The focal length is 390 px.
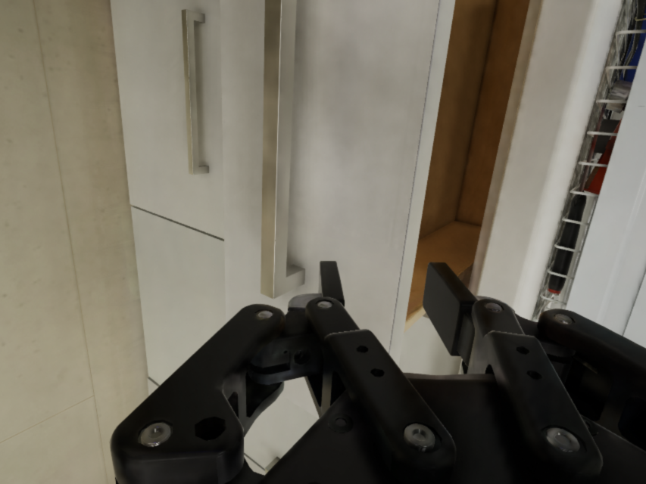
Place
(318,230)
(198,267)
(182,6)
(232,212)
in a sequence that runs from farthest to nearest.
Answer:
1. (198,267)
2. (182,6)
3. (232,212)
4. (318,230)

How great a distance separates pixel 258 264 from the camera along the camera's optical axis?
0.301 metres

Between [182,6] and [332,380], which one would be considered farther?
[182,6]

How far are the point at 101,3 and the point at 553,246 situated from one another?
3.056ft

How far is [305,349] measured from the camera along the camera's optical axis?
12.1 centimetres

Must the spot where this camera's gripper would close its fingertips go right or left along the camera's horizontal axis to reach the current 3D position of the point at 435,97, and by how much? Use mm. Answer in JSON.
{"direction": "right", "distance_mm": 34}

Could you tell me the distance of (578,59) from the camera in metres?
0.309

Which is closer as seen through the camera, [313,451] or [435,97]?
[313,451]

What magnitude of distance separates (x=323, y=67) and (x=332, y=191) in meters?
0.072

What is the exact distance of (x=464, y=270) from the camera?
0.495 m

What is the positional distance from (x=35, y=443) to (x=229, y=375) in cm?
111.9

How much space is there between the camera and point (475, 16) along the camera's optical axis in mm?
551

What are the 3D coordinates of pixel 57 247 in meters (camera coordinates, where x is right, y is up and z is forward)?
(-0.569, -0.012, 0.825)

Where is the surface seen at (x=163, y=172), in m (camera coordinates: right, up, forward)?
(-0.301, 0.131, 0.731)

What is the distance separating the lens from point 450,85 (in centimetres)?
54.2

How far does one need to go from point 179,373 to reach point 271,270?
0.160 m

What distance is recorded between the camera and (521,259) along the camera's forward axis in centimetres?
36.7

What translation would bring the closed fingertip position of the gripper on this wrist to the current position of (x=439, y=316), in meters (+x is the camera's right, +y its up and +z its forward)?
(0.020, -0.011, -0.019)

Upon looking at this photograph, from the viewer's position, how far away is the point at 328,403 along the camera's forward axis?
3.99 inches

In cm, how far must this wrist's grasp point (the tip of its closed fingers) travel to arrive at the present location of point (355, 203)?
7.7

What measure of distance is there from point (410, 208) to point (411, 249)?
1.14 inches

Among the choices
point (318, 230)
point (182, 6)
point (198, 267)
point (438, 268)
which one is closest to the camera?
point (438, 268)

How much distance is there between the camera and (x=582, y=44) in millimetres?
306

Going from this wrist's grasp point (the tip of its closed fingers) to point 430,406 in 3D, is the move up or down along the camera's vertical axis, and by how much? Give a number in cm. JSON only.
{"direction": "down", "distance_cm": 1.8}

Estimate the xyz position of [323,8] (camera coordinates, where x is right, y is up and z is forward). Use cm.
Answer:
(0.0, 13.1, 21.9)

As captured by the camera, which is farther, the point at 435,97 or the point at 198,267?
the point at 198,267

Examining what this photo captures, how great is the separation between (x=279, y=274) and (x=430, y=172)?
382 mm
